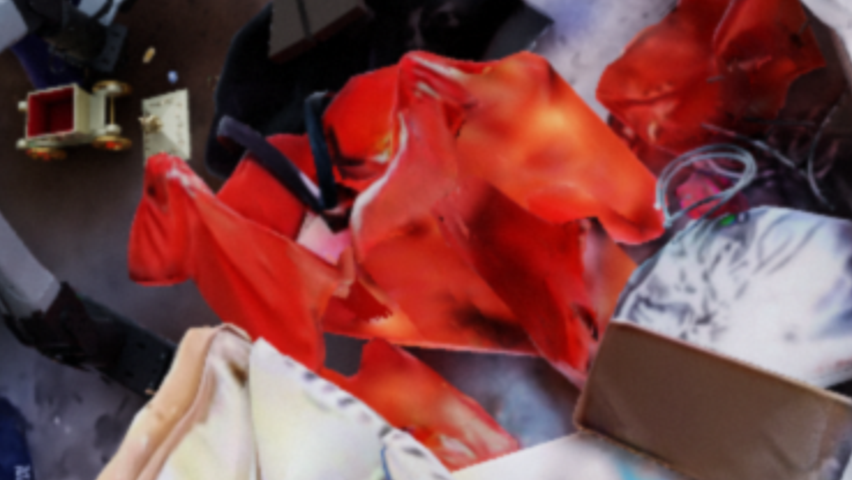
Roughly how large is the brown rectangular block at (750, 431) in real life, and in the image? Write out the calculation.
Real span ≈ 16.3 cm
Opposite edges: (591, 368), (844, 469)
Span in pixels = √((844 - 591)² + (469 - 368)²) = 272 px
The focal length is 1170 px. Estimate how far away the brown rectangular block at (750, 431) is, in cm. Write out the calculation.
Depth = focal length · real span / span in pixels = 1170 · 16.3 / 272 = 70.1 cm
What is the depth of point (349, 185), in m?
1.116
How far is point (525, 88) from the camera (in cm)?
104.4
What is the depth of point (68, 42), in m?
1.497
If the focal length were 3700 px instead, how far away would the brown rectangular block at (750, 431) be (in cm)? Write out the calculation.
Depth = focal length · real span / span in pixels = 3700 · 16.3 / 272 = 221.7 cm
